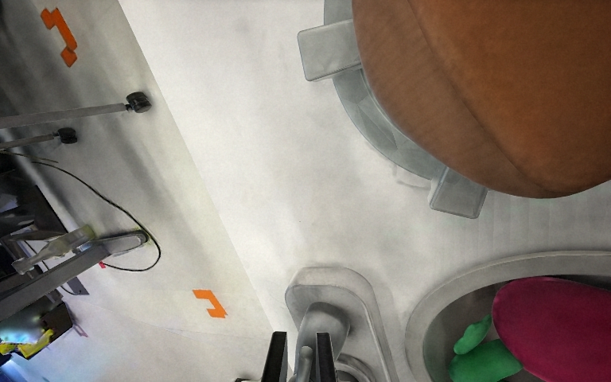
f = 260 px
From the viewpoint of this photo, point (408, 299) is 15.6 centimetres away.
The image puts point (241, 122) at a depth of 15.0 centimetres.
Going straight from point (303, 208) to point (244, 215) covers 4.7 centimetres.
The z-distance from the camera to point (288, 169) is 15.1 centimetres.
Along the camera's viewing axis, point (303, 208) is 15.8 centimetres out.
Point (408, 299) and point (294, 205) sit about 8.9 centimetres from each other.
